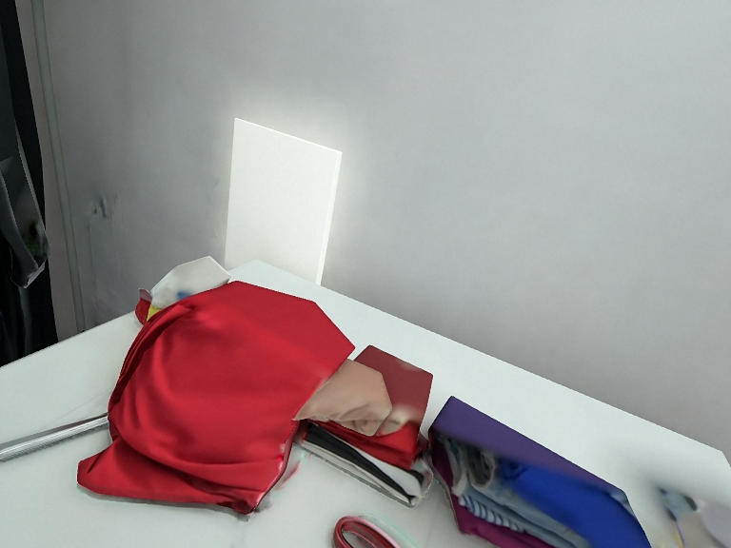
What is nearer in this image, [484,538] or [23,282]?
[484,538]

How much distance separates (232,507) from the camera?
0.36 m

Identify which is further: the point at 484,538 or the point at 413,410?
the point at 413,410

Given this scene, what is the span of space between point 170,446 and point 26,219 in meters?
0.72

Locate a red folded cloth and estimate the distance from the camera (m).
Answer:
(250,342), 0.453 m

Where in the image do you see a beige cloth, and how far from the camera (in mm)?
(335, 404), 436 mm

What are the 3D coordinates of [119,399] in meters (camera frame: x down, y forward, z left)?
(0.141, 0.432, 0.277)

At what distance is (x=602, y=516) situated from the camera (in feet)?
1.26

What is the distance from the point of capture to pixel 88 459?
379 millimetres

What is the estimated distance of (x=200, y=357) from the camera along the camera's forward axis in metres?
0.42

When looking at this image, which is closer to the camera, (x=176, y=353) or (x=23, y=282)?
(x=176, y=353)

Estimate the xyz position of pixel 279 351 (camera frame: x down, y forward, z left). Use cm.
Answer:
(9.3, 45.8, 10.3)

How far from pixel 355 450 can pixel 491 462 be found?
0.15 m

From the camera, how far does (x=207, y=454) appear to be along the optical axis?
0.37 m

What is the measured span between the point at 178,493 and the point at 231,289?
278 mm

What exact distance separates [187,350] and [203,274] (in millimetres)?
182

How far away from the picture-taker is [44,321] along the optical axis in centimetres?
109.3

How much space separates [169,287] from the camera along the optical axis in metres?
0.56

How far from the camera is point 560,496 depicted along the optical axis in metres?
0.39
